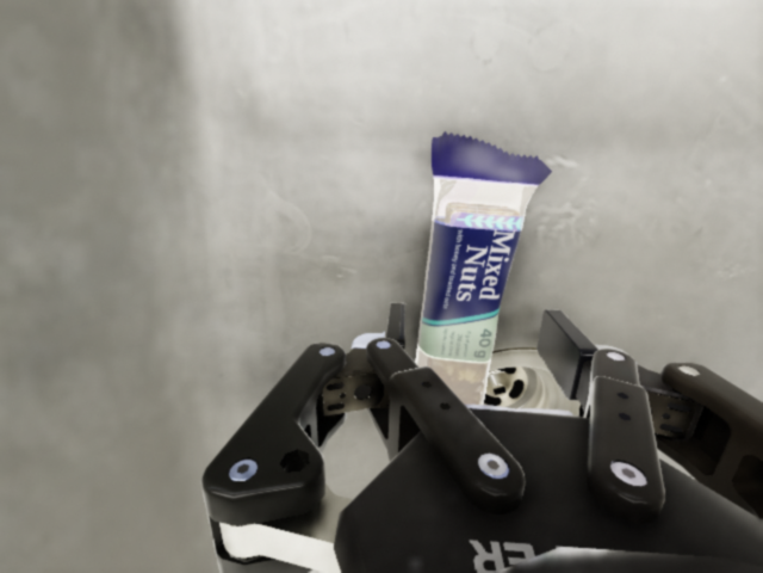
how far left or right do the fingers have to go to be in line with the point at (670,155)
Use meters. Around 0.074 m right.
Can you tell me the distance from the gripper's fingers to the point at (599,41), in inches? My estimate: 4.7 in.
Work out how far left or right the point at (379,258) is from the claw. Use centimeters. Approximately 4.3 cm left.
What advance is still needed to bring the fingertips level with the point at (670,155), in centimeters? Approx. 0.6 cm.
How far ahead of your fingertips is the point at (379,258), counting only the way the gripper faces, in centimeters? 0.7 cm from the fingertips.
